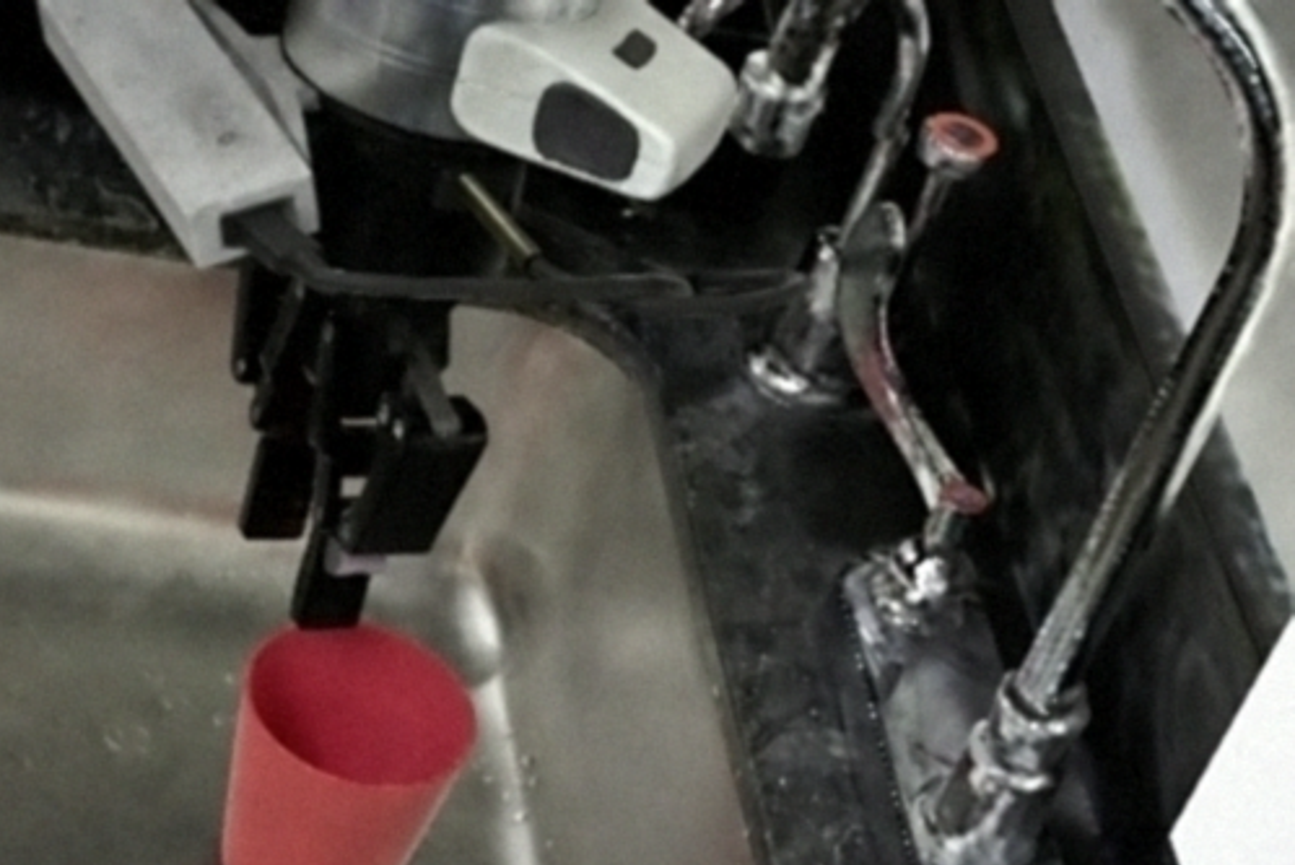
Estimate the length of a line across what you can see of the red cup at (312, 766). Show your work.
Actual size ≈ 6.9 cm
Endpoints: (236, 728), (427, 824)
Size in pixels = √((427 - 236)² + (824 - 728)²) = 214 px
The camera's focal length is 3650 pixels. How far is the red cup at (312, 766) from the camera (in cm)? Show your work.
Depth = focal length × actual size / size in pixels = 3650 × 6.9 / 214 = 117.7 cm
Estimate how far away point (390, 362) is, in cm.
108.7
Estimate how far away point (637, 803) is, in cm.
120.2
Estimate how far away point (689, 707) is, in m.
1.17
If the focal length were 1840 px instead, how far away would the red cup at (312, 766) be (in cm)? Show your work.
Depth = focal length × actual size / size in pixels = 1840 × 6.9 / 214 = 59.3 cm
